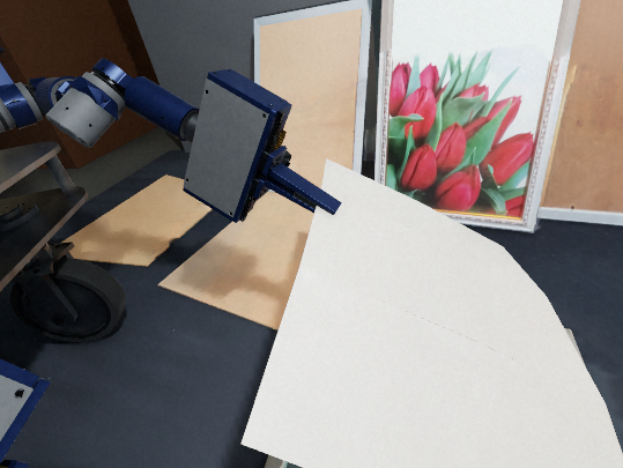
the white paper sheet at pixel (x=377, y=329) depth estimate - 0.295 m
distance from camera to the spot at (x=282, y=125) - 0.383 m
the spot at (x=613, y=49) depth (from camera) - 0.621 m
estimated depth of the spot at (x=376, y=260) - 0.358 m
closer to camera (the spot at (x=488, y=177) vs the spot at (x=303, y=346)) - The spot at (x=303, y=346)
